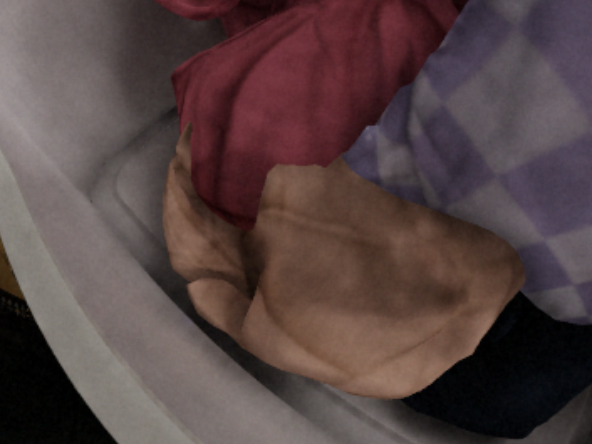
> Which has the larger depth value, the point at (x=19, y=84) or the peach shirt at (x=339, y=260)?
the point at (x=19, y=84)
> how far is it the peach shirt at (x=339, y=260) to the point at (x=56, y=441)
33.2 cm
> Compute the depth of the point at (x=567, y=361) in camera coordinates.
5.7 cm
